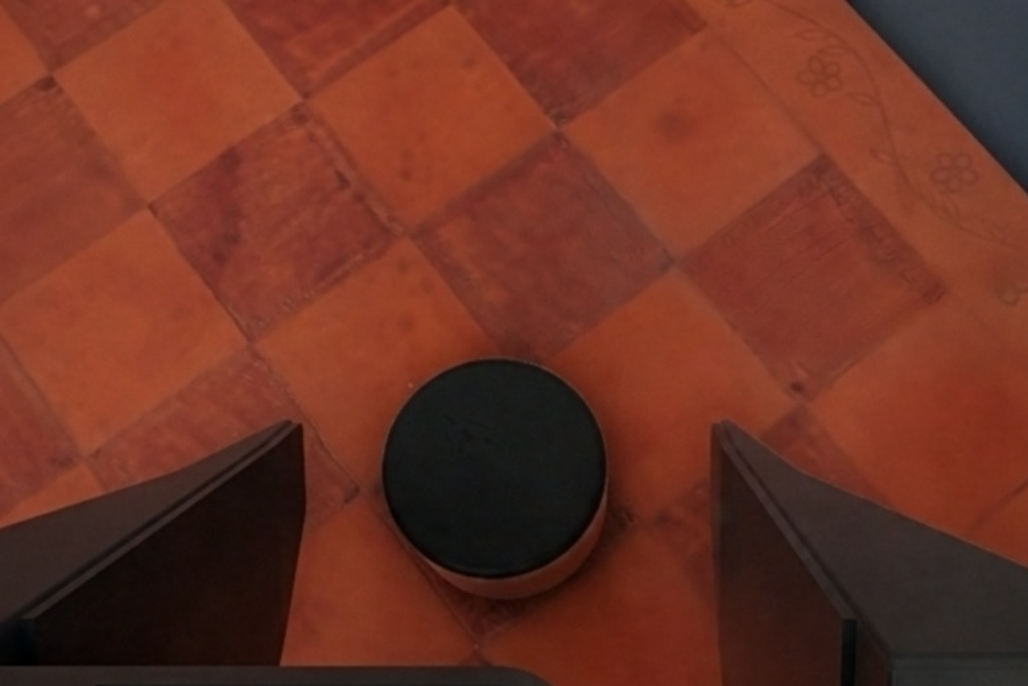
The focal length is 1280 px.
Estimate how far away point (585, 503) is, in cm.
16.2
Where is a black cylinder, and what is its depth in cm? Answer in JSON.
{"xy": [514, 473], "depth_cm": 16.2}
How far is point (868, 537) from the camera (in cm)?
10.9
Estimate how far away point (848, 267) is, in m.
0.196
